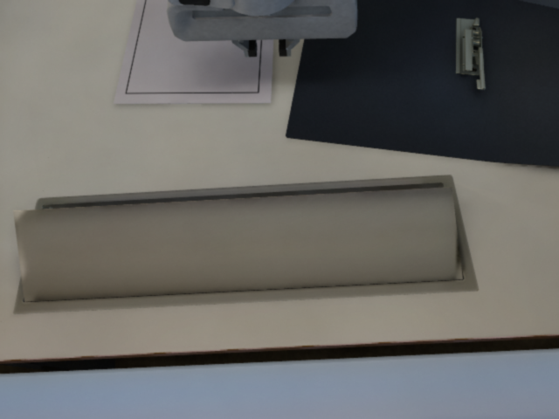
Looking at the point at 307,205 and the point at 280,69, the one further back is the point at 280,69.
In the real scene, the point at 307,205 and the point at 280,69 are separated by 23.8 centimeters, point to point.
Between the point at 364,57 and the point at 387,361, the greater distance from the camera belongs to the point at 364,57.
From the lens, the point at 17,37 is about 64.1 centimeters away.
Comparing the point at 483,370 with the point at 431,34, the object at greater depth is the point at 431,34.
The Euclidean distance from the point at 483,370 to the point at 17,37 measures 73.4 centimeters.
